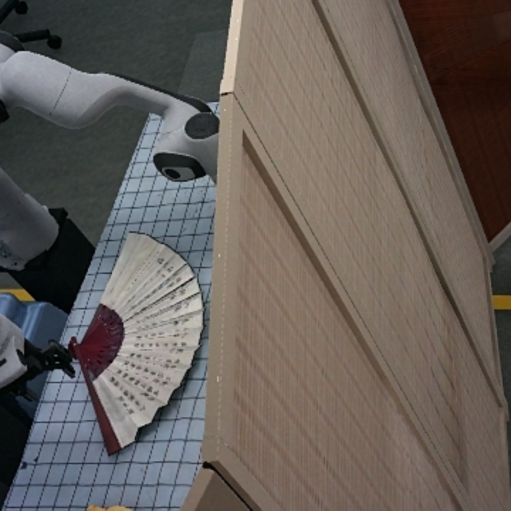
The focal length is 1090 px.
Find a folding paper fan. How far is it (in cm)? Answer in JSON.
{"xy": [121, 395], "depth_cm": 224.6}
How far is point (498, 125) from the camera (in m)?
2.804
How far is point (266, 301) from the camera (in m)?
1.220
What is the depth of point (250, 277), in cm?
118.5
